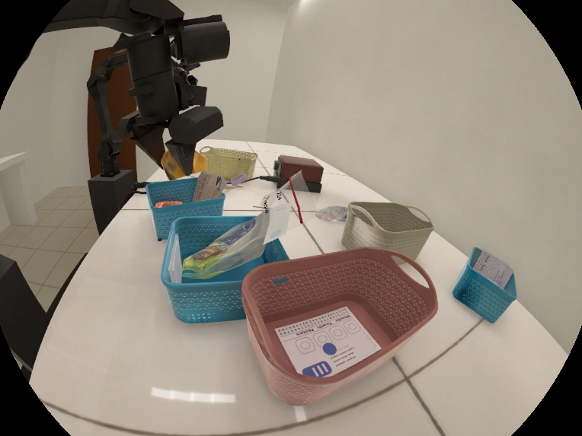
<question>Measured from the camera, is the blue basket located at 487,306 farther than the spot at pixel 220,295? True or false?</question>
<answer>true</answer>
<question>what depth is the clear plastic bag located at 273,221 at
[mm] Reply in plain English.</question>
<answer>Close to 216 millimetres.</answer>
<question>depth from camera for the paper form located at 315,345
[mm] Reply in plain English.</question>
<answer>Roughly 212 millimetres.</answer>
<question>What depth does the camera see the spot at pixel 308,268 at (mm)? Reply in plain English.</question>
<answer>About 227 millimetres from the camera.</answer>
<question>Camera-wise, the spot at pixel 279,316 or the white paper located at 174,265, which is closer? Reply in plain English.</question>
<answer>Looks like the white paper located at 174,265.</answer>
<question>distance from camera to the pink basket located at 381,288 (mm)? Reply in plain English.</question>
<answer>259 millimetres from the camera.</answer>
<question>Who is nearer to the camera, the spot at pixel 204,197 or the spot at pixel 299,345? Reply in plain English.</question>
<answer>The spot at pixel 299,345 is in front.</answer>
